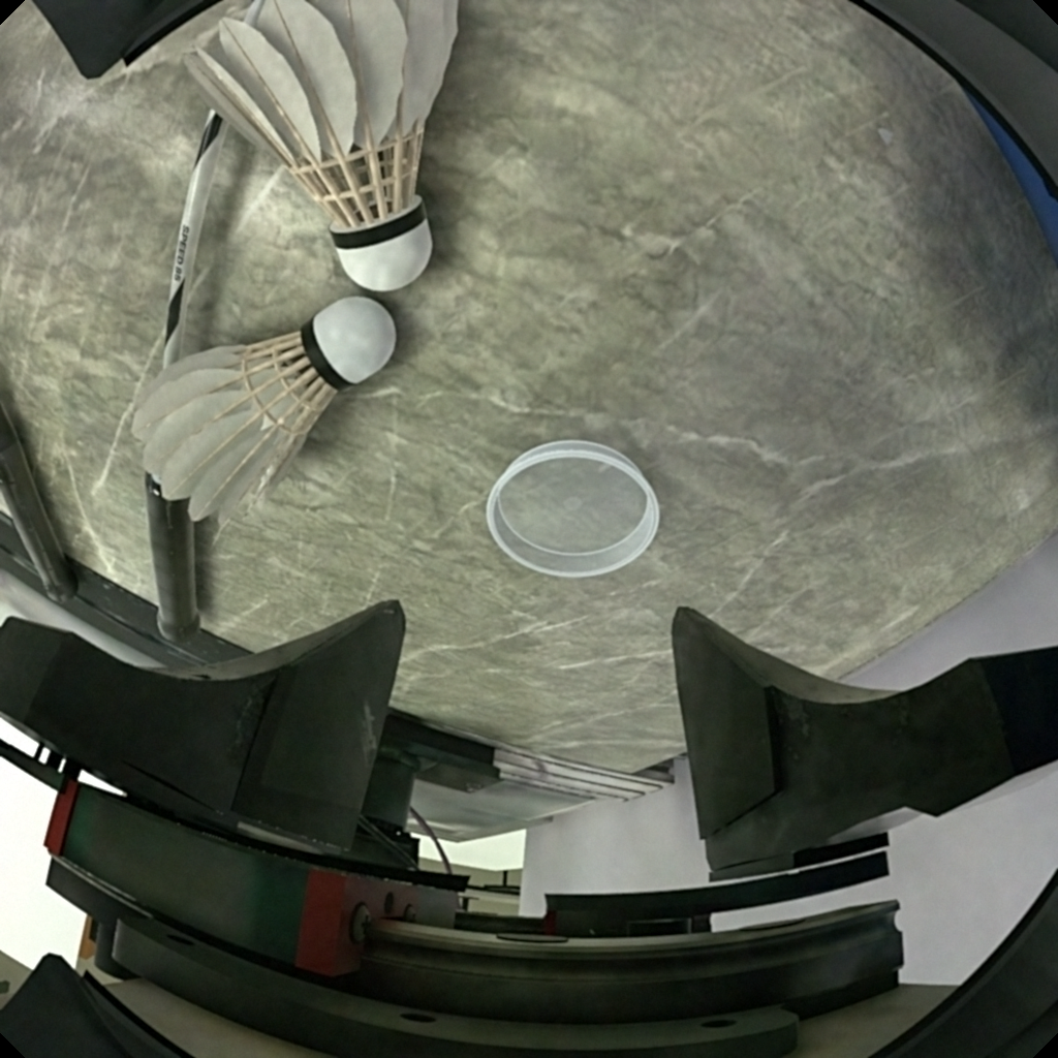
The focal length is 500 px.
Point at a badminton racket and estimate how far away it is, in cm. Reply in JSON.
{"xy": [37, 538], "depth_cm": 23.0}
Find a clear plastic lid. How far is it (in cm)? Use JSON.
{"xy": [565, 484], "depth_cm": 19.6}
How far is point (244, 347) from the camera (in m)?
0.14
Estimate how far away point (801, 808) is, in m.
0.06
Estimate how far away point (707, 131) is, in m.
0.10
